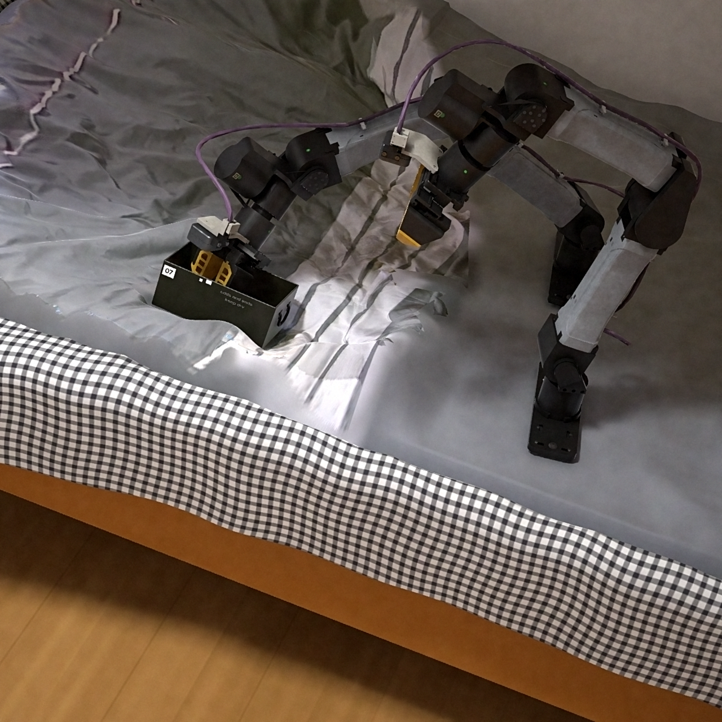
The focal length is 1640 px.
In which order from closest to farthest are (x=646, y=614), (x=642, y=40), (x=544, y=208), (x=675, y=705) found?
(x=646, y=614) → (x=675, y=705) → (x=544, y=208) → (x=642, y=40)

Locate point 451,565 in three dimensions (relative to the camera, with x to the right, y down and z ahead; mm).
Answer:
(126, 286, 2294)

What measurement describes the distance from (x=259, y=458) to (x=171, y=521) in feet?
0.930

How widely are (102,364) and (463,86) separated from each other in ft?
2.155

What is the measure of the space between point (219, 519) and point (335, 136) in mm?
579

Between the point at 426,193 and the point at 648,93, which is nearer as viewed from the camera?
the point at 426,193

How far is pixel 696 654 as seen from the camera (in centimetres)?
223.2

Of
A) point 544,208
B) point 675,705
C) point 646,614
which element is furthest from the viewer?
point 544,208

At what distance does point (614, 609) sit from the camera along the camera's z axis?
2.228 metres

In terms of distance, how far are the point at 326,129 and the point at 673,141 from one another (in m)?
0.530

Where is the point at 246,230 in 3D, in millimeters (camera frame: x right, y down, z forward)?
(-166, -189, 2386)

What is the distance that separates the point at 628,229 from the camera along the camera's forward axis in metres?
2.162

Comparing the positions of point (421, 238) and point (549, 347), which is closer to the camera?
point (421, 238)

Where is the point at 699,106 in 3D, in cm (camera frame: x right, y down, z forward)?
(66.1, -49.6, 320.4)

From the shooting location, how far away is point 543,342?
91.58 inches

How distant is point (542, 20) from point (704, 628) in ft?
4.735

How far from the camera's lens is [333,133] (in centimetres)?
238.0

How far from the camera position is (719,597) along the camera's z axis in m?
2.182

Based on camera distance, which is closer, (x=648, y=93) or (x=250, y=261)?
(x=250, y=261)

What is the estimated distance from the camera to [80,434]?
233.4 centimetres

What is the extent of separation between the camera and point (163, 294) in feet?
7.859

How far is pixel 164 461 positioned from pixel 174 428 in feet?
0.227

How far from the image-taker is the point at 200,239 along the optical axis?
233.1 centimetres
